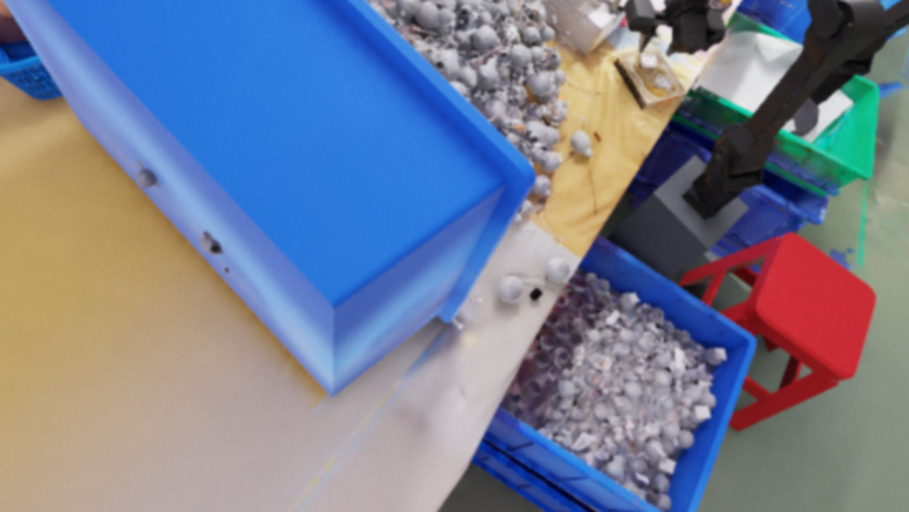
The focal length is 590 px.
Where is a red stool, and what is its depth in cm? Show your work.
Position in the image: (823, 300)
Endpoints: (756, 243), (816, 395)
Size in the image = √((816 - 756)² + (395 - 243)²) = 163 px
Physical size ≈ 39.7 cm
Distance = focal length · physical size / size in the image = 590 · 39.7 / 163 = 143.7 cm
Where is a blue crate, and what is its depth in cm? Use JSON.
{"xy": [360, 173], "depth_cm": 47.1}
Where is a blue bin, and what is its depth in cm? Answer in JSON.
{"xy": [628, 280], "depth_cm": 120.1}
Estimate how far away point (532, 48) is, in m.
0.929
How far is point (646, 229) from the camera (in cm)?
112.1
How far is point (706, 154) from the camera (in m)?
1.650
